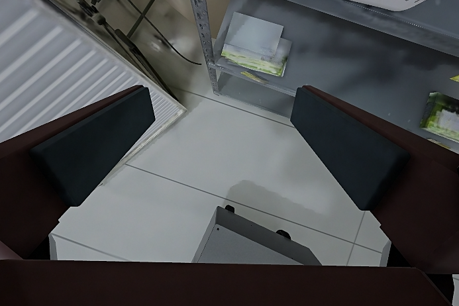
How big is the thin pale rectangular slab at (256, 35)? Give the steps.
Actual size ~ 19.3 cm
Edges: (229, 27), (278, 42)
Apparent size = sqrt((278 - 229)**2 + (42 - 27)**2) = 51 px
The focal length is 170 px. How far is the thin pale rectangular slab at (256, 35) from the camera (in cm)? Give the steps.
Depth = focal length * actual size / apparent size = 170 * 19.3 / 51 = 64.3 cm
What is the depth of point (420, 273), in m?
0.017
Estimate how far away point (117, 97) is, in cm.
6.9
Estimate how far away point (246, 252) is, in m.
0.712
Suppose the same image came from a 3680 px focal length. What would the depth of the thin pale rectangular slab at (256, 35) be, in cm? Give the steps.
Depth = focal length * actual size / apparent size = 3680 * 19.3 / 51 = 1392.6 cm
